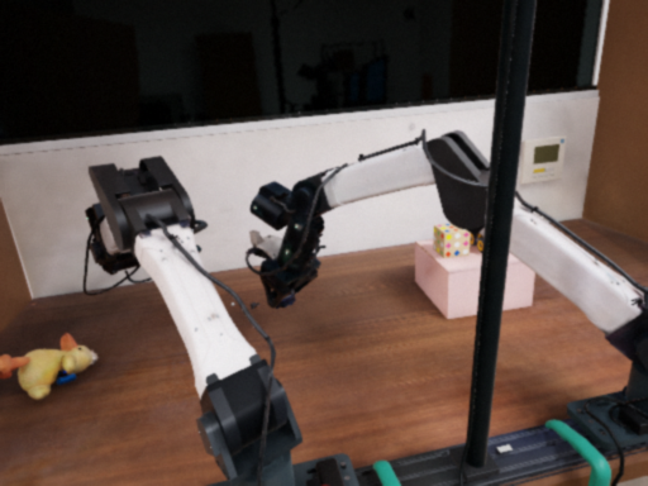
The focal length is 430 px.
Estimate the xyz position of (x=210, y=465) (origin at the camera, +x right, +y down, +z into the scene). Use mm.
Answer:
(-149, 291, 568)

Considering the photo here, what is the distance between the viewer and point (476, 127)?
3.889ft

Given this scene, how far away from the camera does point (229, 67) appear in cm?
106.0

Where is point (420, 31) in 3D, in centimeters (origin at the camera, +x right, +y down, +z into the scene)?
(25.1, -55.0, 112.4)

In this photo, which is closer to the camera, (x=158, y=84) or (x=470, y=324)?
(x=470, y=324)

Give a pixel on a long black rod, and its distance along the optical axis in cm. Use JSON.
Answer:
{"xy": [481, 298], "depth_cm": 41.8}

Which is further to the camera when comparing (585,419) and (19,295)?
(19,295)

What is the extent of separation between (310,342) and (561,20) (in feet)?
3.650

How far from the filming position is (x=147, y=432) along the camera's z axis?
0.632 meters

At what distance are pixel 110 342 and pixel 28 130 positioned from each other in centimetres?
55.2

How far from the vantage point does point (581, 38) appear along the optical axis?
4.005 feet

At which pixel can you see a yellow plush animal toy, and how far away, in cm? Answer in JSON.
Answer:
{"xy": [34, 382], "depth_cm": 70.6}

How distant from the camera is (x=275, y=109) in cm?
111.4

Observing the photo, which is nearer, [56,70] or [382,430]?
[382,430]

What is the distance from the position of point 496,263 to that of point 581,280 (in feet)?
0.634

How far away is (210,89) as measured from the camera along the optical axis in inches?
42.03

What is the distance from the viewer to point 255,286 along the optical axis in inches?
41.97

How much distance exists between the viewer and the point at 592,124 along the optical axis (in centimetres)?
125.4

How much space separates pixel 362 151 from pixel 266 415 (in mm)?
846
